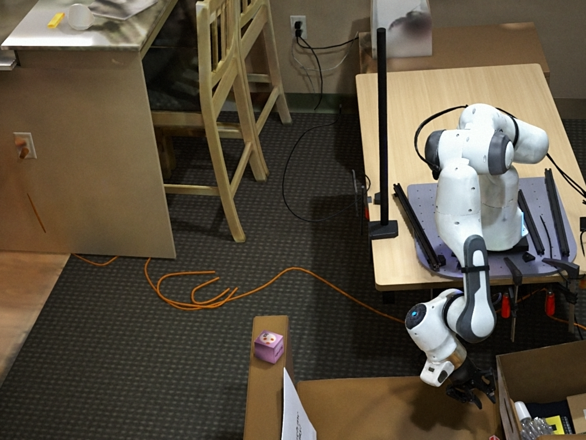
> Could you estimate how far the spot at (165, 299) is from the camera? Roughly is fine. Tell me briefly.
About 4.3 meters from the camera.
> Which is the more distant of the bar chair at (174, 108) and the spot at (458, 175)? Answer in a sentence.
The bar chair at (174, 108) is more distant.
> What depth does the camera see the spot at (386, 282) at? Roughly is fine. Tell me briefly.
Maybe 3.1 meters.
